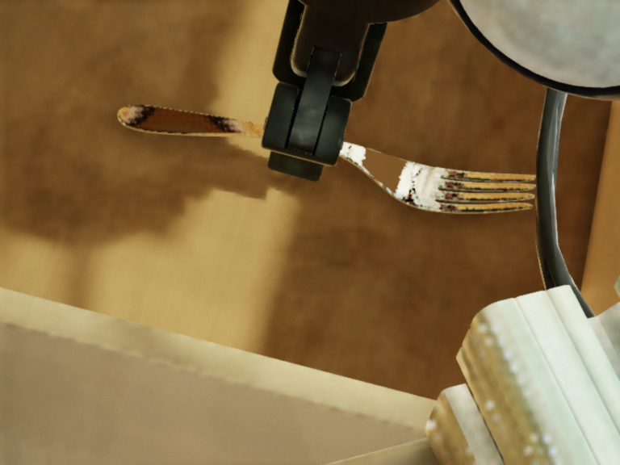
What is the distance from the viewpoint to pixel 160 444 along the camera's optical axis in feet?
1.96

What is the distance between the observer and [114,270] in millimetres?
755

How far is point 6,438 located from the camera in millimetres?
617

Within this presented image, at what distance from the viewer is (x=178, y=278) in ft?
2.48

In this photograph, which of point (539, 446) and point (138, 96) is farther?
point (138, 96)

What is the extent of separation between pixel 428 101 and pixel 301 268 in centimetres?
10.6

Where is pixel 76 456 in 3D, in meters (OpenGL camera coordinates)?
(-0.075, -0.072, -0.617)

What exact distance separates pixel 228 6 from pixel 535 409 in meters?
0.59

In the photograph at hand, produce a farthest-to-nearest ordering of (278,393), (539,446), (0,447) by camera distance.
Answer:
(0,447)
(278,393)
(539,446)

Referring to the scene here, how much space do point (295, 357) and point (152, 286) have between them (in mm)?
63

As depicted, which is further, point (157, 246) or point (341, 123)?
point (157, 246)

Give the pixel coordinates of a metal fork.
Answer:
(414,193)

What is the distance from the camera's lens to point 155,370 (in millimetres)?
564

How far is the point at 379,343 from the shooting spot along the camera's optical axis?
752 millimetres

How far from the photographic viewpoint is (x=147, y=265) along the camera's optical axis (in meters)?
0.76

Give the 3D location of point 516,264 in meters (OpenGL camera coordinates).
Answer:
(0.084, -0.013, -0.782)

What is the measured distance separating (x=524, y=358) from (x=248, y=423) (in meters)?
0.32

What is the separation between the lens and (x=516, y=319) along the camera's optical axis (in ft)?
0.89
